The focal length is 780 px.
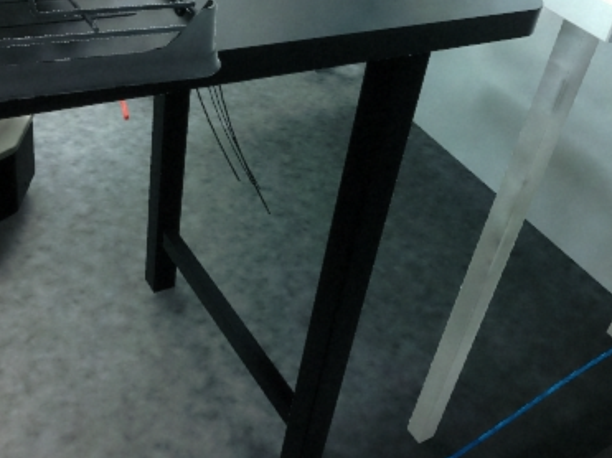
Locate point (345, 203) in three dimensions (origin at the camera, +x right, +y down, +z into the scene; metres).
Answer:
(0.040, -0.026, 0.786)

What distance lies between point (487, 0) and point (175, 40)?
0.993ft

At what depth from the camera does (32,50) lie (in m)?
0.426

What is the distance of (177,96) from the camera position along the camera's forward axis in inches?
43.94

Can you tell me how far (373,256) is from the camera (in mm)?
827

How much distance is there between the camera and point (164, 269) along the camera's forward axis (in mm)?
1320

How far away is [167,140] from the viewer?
45.52 inches

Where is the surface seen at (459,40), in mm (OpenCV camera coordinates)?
(119, -147, 600)

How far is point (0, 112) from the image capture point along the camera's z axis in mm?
430

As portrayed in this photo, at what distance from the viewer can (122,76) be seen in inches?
16.93

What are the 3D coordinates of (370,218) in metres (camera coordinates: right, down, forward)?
(0.064, -0.011, 0.783)

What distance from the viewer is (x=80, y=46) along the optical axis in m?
0.437

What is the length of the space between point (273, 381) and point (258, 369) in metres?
0.033

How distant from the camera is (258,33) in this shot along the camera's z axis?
51.0cm

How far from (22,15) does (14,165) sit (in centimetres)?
93.2

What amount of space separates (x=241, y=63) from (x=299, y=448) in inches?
25.17

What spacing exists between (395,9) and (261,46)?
0.135 meters

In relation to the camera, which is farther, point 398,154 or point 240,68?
point 398,154
